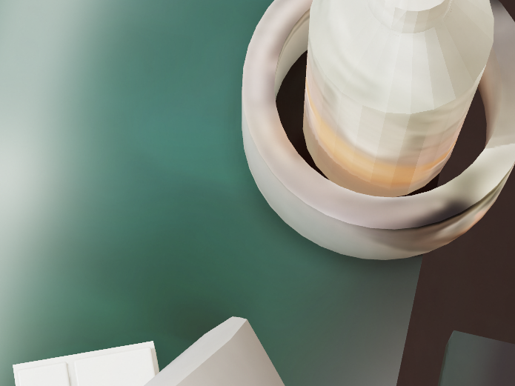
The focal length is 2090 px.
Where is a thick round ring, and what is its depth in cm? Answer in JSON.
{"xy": [401, 235], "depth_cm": 70.9}
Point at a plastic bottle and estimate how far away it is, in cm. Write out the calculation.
Position in the image: (367, 141)
Edge pixels: (307, 54), (476, 89)
Span in the image = sqrt((476 - 307)^2 + (89 - 54)^2) = 173 px
Physical span: about 5.4 cm
Depth = focal length * physical span / span in the image = 2090 * 5.4 / 173 = 65.2 cm
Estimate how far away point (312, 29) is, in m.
0.648
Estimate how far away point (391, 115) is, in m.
0.645
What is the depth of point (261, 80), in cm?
71.2
